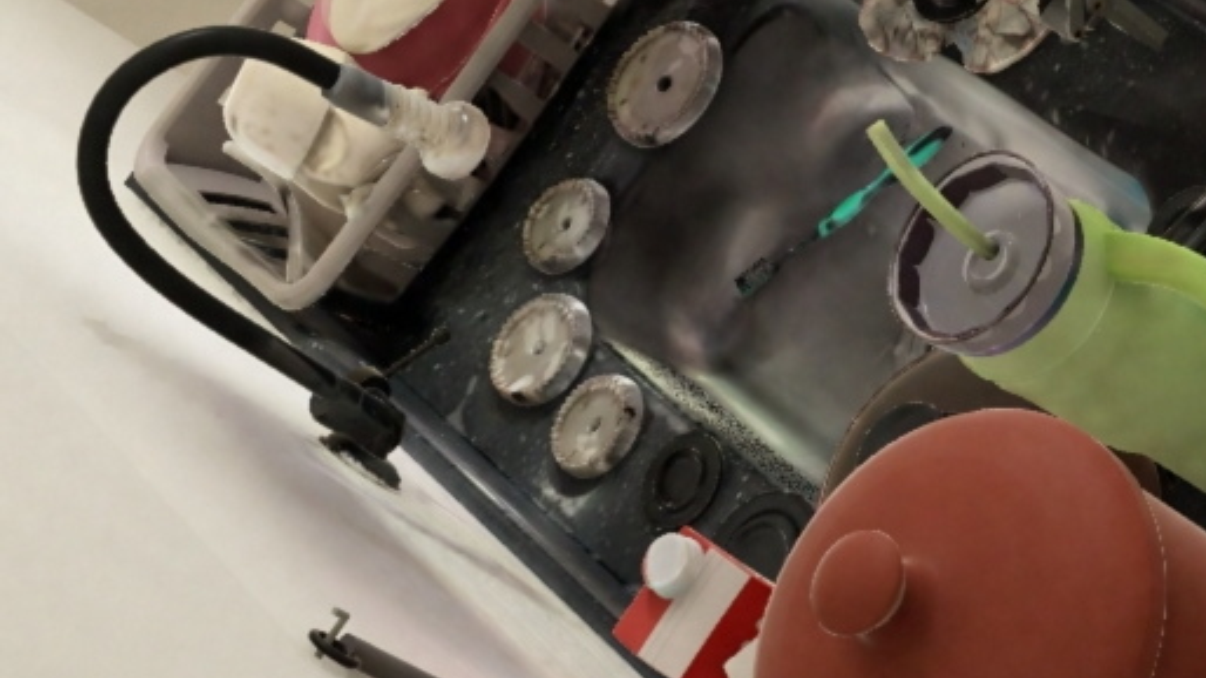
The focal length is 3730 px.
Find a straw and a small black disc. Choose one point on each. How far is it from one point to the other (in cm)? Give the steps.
Straw: at (890, 148), depth ~ 190.6 cm
Small black disc: at (695, 465), depth ~ 238.3 cm
Gap in the image plane ~ 23.7 cm
Depth gap = 238.3 - 190.6 = 47.7 cm
Distance = sqrt(gap in the image plane**2 + depth gap**2) = sqrt(23.7**2 + 47.7**2) = 53.3 cm
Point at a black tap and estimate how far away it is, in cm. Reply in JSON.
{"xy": [390, 111], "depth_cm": 215.4}
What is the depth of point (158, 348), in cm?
219.9
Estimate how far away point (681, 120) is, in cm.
254.1
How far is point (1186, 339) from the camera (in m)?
1.965
